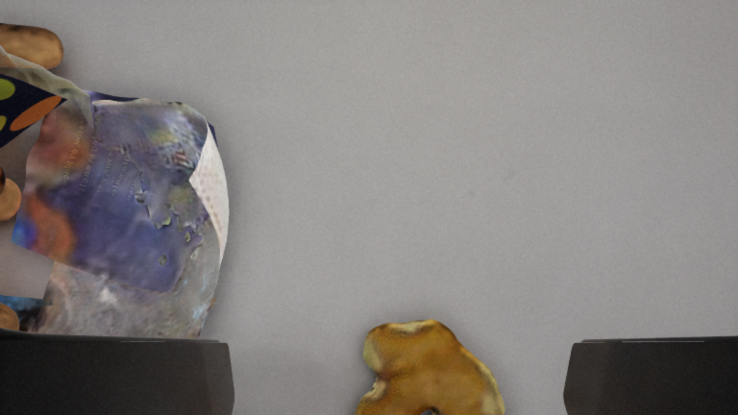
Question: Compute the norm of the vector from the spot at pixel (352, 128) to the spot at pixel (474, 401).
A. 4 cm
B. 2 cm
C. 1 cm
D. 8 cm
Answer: D

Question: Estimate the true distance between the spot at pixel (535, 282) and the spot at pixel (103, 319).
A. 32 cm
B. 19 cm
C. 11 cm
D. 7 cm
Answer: C

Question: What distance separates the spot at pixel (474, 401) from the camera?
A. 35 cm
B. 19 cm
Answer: B

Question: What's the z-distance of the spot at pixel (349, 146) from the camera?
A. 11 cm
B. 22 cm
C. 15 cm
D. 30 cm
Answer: B

